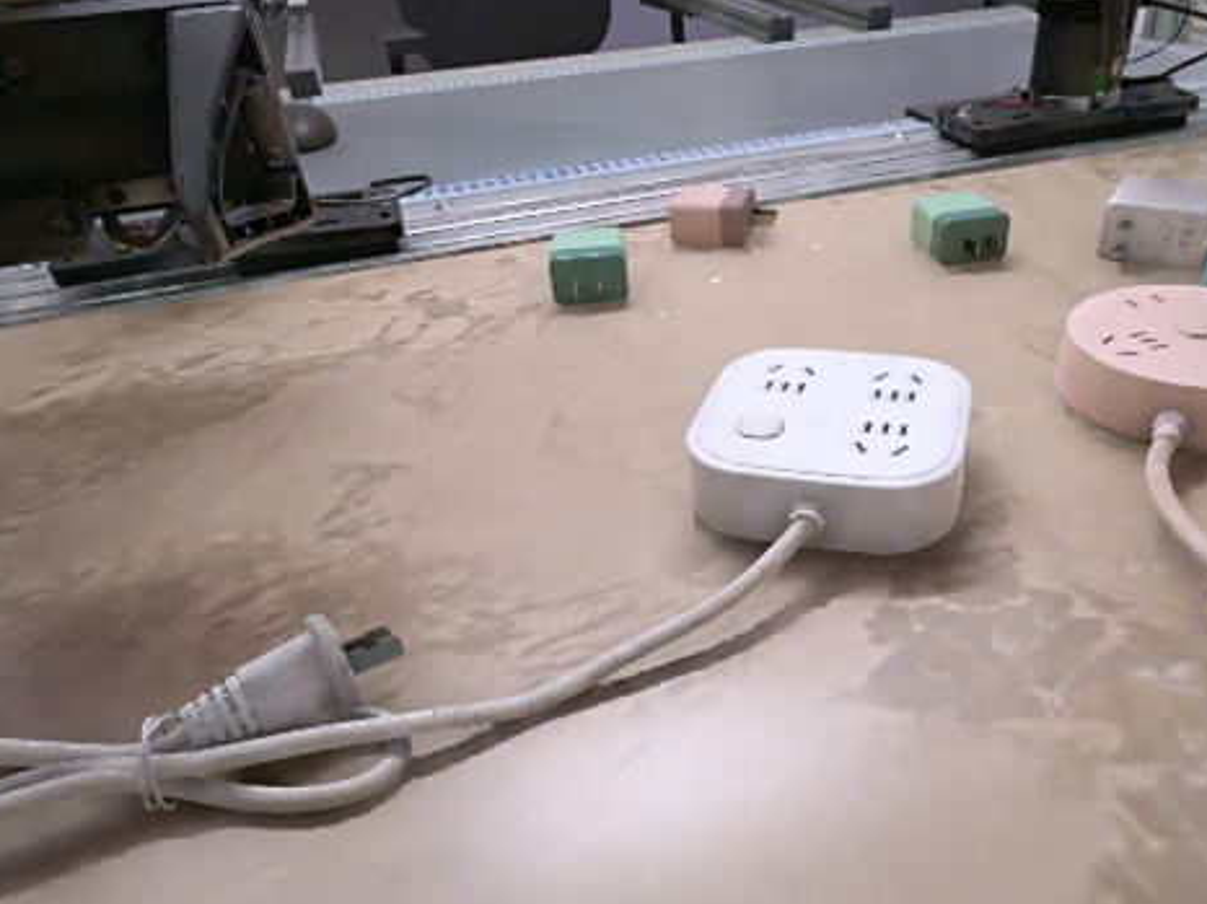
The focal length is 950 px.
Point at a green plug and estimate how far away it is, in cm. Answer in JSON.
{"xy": [959, 224], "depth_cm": 51.8}
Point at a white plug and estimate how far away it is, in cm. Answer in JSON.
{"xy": [1143, 231], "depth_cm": 51.3}
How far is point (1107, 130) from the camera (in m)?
0.727
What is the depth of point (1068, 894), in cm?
22.3
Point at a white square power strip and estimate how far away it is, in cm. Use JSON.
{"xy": [837, 433], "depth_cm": 33.3}
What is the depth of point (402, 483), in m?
0.380
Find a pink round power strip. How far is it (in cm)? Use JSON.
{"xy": [1140, 369], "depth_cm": 36.3}
